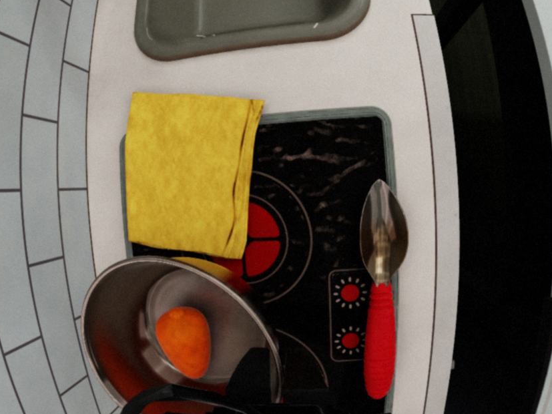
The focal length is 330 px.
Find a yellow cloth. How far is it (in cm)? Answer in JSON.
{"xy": [199, 193], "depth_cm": 21.9}
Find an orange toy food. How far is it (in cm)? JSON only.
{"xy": [175, 328], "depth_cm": 16.3}
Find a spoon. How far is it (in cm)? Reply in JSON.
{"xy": [382, 234], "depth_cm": 20.7}
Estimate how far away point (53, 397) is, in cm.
16.2
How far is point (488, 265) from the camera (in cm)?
67.8
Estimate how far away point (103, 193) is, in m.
0.243
